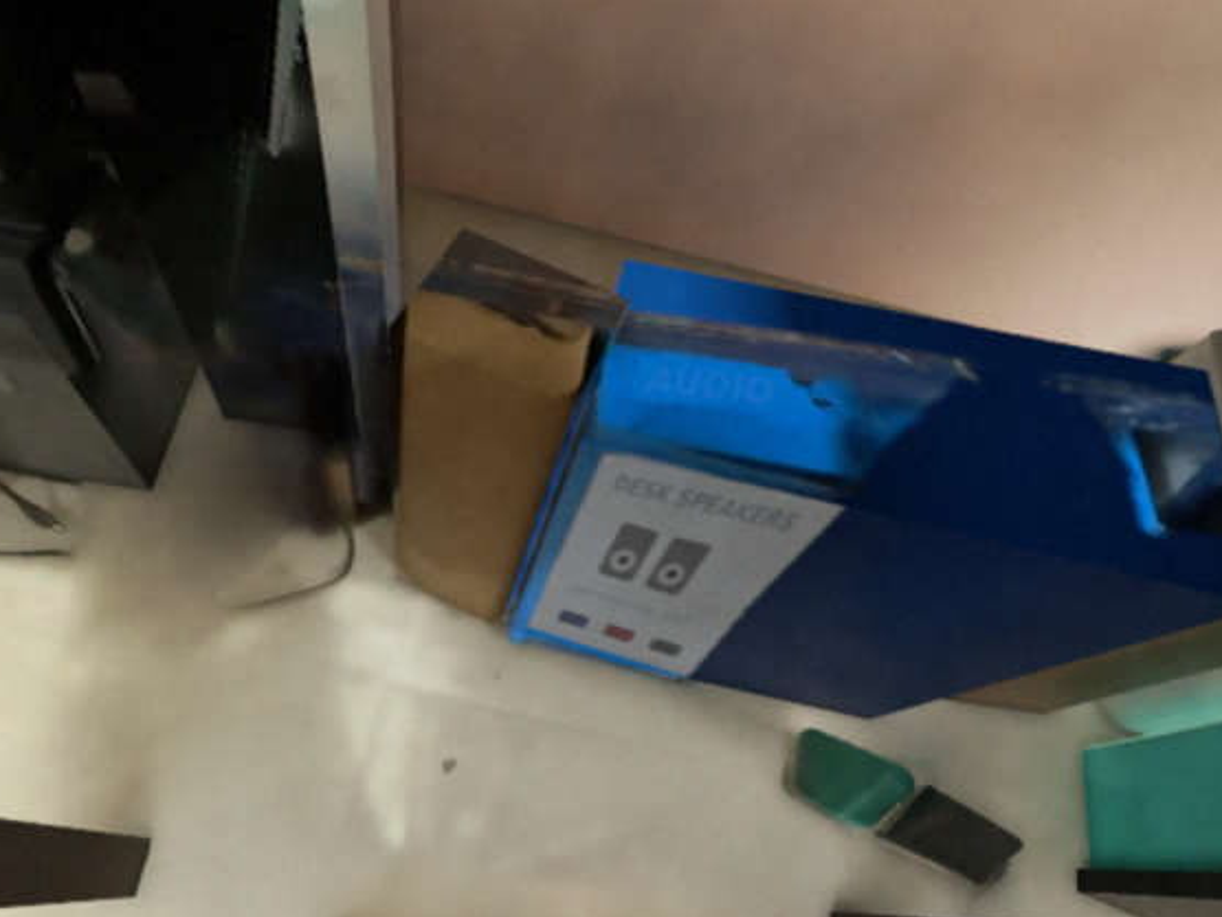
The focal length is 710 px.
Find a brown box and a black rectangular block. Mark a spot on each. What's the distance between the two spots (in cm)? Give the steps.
Brown box: at (519, 341), depth ~ 44.5 cm
Black rectangular block: at (950, 847), depth ~ 64.1 cm
Gap across the image ~ 56.9 cm
Depth gap = 64.1 - 44.5 = 19.6 cm
Total distance = sqrt(gap across the image**2 + depth gap**2) = sqrt(56.9**2 + 19.6**2) = 60.2 cm
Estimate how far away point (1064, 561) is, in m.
0.414
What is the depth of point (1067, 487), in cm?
43.2
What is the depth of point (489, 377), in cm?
43.6
